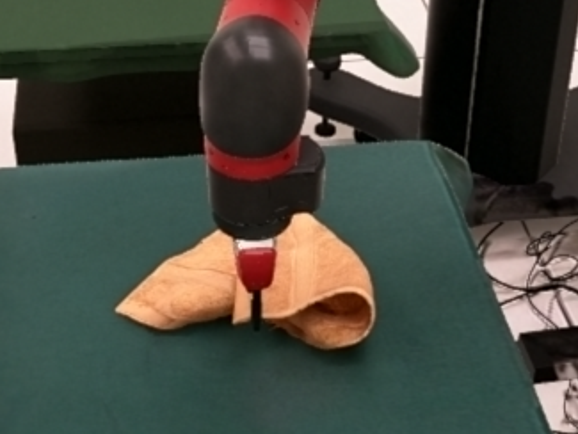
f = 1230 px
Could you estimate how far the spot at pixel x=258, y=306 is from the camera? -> 3.9 ft
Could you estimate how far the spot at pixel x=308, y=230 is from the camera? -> 4.6 ft
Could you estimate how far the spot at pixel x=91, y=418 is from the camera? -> 4.0 ft
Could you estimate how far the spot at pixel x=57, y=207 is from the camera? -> 4.9 ft
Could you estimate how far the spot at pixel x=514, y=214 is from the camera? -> 8.3 ft
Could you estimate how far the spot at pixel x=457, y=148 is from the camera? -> 8.3 ft
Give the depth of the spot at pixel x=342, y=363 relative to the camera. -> 4.2 ft
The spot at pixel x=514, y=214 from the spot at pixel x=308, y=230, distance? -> 4.0 ft
